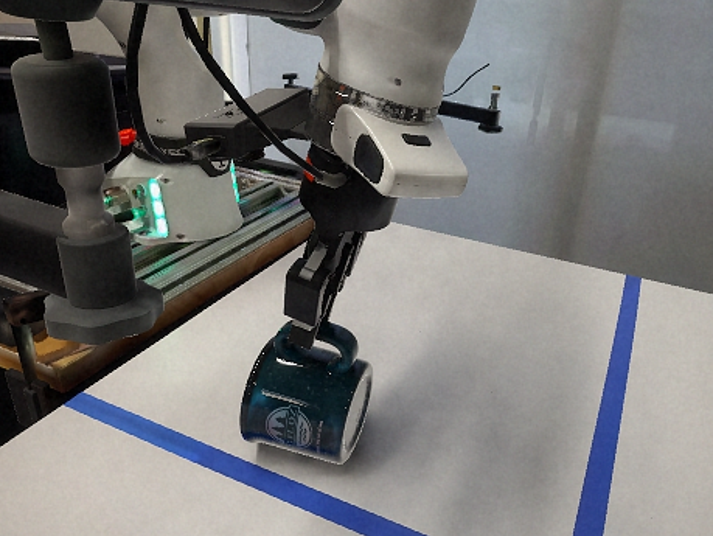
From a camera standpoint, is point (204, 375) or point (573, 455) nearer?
point (573, 455)

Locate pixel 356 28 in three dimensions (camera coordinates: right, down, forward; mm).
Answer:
(1, -148, 371)

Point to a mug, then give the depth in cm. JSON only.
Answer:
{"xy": [281, 410], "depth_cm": 51.7}

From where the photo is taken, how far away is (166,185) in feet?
2.643

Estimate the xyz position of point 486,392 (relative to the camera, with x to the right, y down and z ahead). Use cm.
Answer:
(14.6, 13.9, 65.7)

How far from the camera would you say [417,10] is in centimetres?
35.2

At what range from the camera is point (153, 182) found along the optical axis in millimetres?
797

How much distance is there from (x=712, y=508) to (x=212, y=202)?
2.234 ft

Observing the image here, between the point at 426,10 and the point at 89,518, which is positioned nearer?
the point at 426,10

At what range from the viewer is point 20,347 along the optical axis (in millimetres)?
636

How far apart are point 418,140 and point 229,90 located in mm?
128

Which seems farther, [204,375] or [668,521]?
[204,375]

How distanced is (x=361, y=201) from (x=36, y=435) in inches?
15.69

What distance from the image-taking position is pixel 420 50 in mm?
369

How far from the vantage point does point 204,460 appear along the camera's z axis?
560mm

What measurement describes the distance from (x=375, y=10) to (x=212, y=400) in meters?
0.434

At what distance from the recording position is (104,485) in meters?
0.533

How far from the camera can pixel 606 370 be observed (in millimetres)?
699
